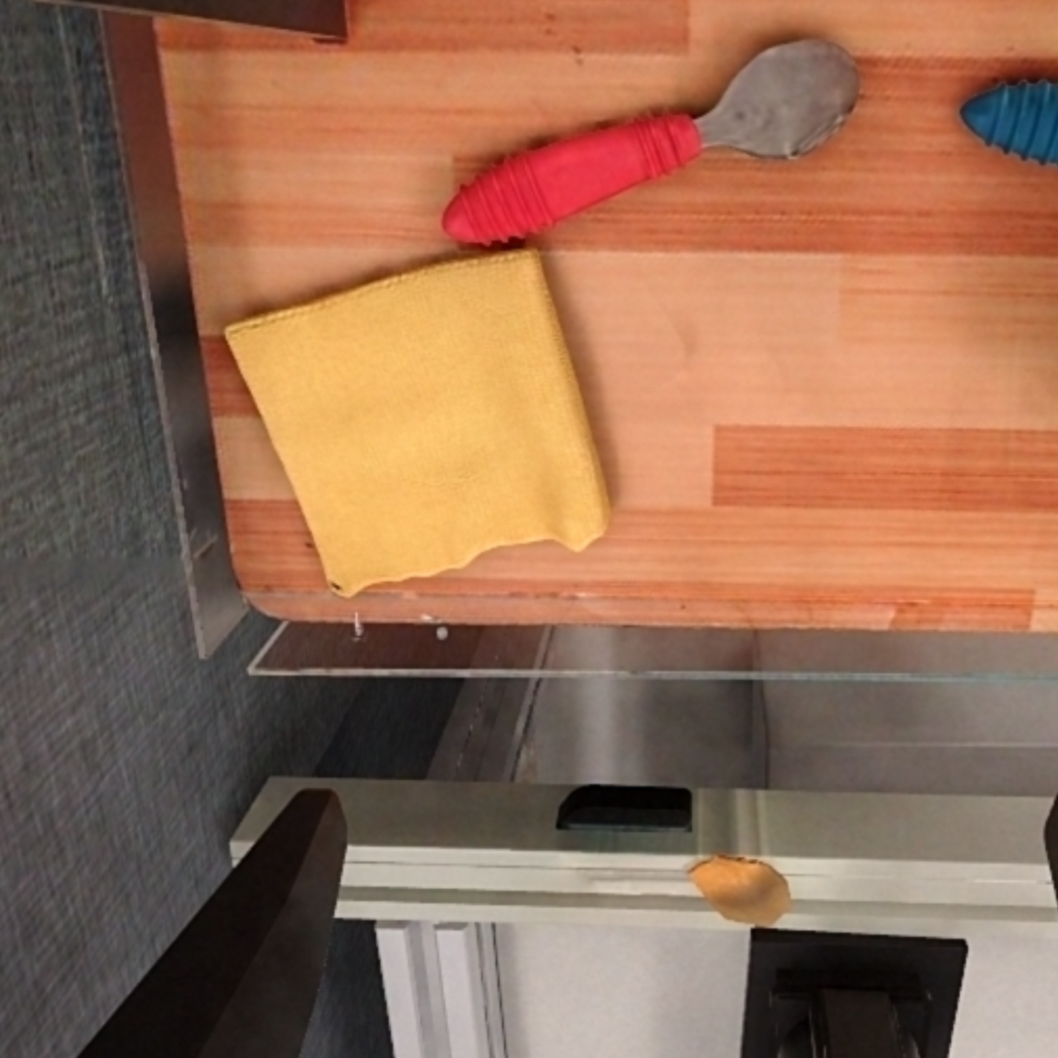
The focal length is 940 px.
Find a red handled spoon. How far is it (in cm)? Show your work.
Position in the image: (793, 93)
Opposite edges: (458, 239), (859, 71)
Size in the image = sqrt((859 - 458)^2 + (239 - 71)^2) = 435 px
True size: about 13.3 cm
Distance = focal length * true size / size in the image = 940 * 13.3 / 435 = 28.7 cm
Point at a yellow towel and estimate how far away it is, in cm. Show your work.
Position in the image: (433, 375)
Opposite edges: (378, 280), (462, 566)
Size in the image = sqrt((462 - 378)^2 + (566 - 280)^2) = 298 px
True size: about 10.3 cm
Distance = focal length * true size / size in the image = 940 * 10.3 / 298 = 32.5 cm
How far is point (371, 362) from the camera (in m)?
0.31
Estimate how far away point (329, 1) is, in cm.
27.6
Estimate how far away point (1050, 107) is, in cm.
27.8
